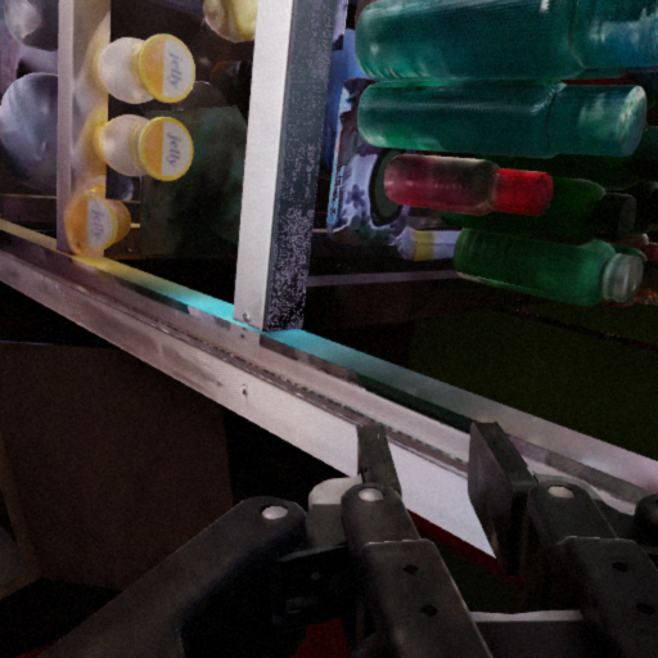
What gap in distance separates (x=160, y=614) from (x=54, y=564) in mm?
568

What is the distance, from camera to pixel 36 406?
0.507 m

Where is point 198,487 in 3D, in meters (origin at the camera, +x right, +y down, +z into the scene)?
(-0.103, 0.126, 0.500)

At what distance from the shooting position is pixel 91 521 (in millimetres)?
543

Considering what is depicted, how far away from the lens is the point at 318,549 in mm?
114

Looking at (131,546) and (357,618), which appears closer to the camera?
(357,618)

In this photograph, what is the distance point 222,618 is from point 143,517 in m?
0.466

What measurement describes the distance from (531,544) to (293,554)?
1.85 inches

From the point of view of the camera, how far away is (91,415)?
497mm

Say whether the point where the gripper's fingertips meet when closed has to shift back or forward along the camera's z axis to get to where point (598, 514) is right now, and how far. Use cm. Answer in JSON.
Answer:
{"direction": "back", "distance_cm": 5.4}

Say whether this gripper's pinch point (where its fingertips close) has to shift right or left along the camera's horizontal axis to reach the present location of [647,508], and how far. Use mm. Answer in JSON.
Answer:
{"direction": "right", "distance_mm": 33}

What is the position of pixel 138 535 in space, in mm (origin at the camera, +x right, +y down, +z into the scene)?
(-162, 175, 537)

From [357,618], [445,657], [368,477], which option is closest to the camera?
[445,657]

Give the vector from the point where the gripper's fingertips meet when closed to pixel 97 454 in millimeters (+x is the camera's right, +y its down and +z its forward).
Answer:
(-213, 67, 344)

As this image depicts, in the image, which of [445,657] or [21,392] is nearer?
[445,657]

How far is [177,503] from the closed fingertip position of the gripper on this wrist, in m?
0.389

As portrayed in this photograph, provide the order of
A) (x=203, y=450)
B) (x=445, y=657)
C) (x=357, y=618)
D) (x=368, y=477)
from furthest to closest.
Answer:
(x=203, y=450) > (x=368, y=477) > (x=357, y=618) > (x=445, y=657)

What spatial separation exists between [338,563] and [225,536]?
22 mm

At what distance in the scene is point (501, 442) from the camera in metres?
0.150

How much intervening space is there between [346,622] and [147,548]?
1.539 feet

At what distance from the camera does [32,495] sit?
54.8cm

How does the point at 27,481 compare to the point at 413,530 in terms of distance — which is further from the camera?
the point at 27,481

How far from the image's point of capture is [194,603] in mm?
90

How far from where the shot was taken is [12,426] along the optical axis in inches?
20.54

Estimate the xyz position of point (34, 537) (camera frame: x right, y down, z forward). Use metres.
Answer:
(-0.266, 0.188, 0.569)

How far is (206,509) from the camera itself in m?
0.507

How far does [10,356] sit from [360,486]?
1.472 ft
